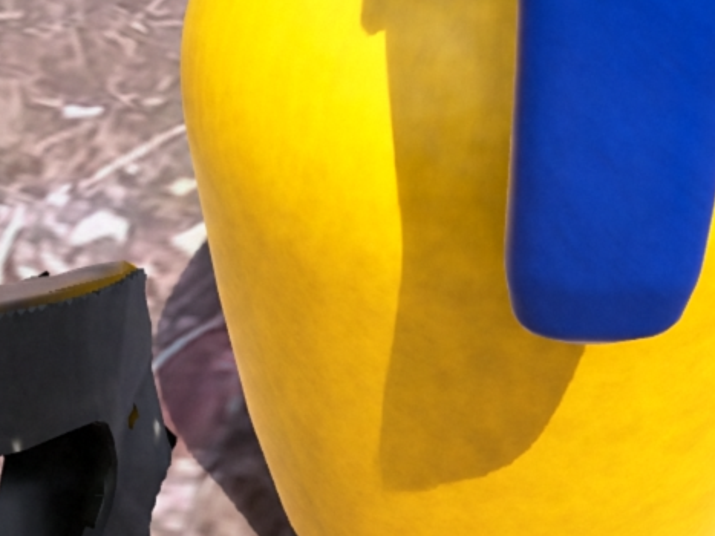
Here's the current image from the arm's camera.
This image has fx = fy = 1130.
Query: In terms of distance from the camera, does pixel column 135, row 17 exceed pixel column 227, row 202? Reply YES or NO.
Result: YES
Query: What's the z-distance of pixel column 323, row 510 from the camera? Round it.
Result: approximately 10 in
Query: Depth of pixel column 291, row 463 from the viewer? Round it.
Result: approximately 10 in
Query: Between pixel column 264, row 69 and pixel column 117, row 239, which is at greater depth?
Result: pixel column 117, row 239
Query: Tell me the distance between pixel column 135, row 17 and pixel column 264, row 69. Round it.
Result: approximately 12 in
